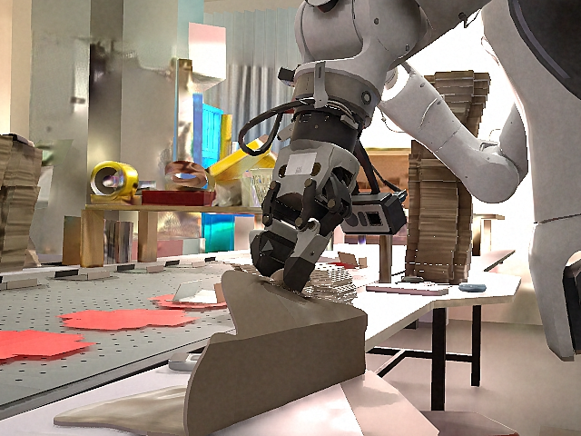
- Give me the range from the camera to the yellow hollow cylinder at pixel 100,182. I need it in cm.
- roughly 197 centimetres
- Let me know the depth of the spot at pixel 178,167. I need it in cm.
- roughly 198 centimetres
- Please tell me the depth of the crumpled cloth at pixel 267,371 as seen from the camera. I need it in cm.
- roughly 53 centimetres
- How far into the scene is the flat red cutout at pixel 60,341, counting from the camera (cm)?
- roughly 81 centimetres
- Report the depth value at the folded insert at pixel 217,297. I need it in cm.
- roughly 119 centimetres
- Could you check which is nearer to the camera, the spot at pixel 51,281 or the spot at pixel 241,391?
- the spot at pixel 241,391
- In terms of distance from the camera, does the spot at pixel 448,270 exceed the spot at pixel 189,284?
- yes
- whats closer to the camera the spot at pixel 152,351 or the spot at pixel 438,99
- the spot at pixel 152,351
